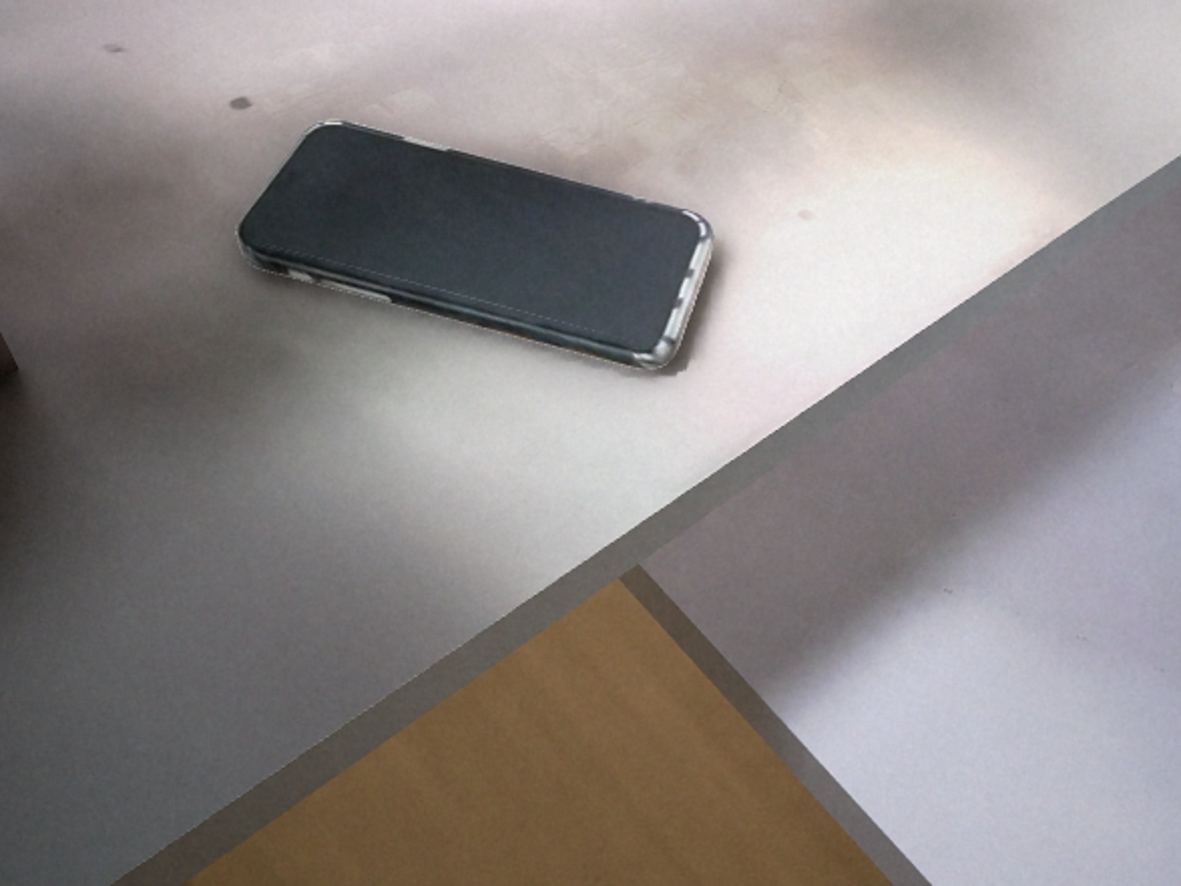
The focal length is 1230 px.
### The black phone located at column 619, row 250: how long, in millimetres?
I'd say 141 mm.

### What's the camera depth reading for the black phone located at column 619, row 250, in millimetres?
Maybe 392 mm.

